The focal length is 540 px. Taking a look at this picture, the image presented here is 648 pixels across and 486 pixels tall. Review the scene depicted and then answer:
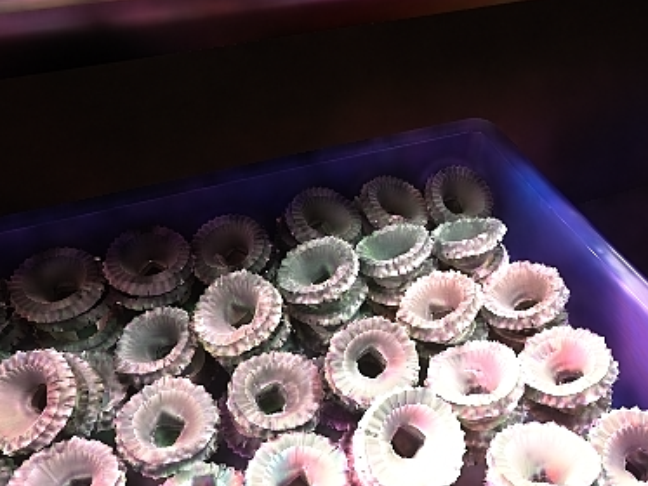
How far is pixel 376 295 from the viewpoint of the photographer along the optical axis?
0.442 metres

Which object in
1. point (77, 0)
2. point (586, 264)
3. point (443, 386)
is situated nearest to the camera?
point (77, 0)

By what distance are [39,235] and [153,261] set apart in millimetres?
84

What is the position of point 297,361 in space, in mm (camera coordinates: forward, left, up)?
(390, 18, -86)

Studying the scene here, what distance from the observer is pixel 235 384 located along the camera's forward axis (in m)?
0.370

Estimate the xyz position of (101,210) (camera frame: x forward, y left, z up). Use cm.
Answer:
(44.3, 17.2, 2.4)

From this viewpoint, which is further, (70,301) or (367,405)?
(70,301)

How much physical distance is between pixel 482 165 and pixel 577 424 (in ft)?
0.836

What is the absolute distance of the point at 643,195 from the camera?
1.246 m

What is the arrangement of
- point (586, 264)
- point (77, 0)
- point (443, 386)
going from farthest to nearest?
point (586, 264) → point (443, 386) → point (77, 0)

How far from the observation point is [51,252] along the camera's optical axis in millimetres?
444

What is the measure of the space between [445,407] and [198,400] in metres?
0.171

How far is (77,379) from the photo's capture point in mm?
382

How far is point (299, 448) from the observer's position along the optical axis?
0.345 meters

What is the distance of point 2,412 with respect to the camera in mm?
366

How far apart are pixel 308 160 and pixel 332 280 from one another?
12.6 centimetres

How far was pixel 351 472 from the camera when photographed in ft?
1.141

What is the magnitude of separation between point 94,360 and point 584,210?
1118mm

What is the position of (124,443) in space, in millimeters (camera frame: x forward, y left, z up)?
(351, 125, -128)

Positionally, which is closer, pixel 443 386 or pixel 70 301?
pixel 443 386

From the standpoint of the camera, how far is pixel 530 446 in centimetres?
32.6

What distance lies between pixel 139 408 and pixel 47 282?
14.1 centimetres
